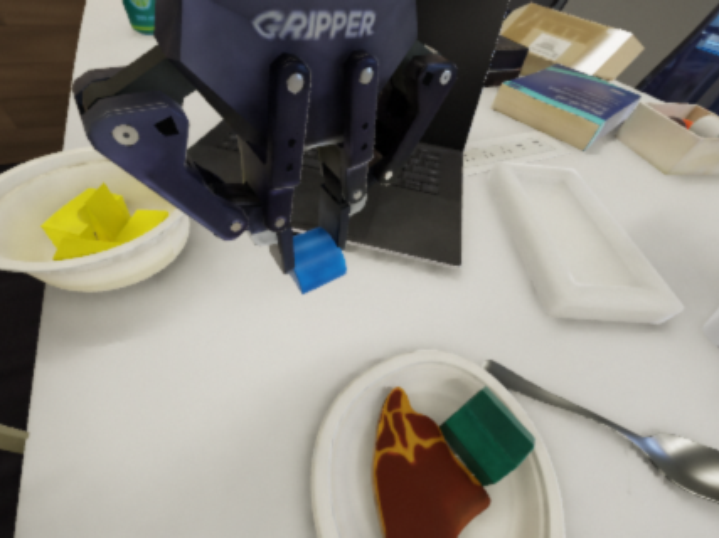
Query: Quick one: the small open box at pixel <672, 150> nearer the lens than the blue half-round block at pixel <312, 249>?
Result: No
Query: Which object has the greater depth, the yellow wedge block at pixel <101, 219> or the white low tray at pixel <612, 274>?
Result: white low tray
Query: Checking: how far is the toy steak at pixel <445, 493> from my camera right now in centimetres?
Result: 17.9
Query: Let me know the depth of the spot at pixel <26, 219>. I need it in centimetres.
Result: 25.8
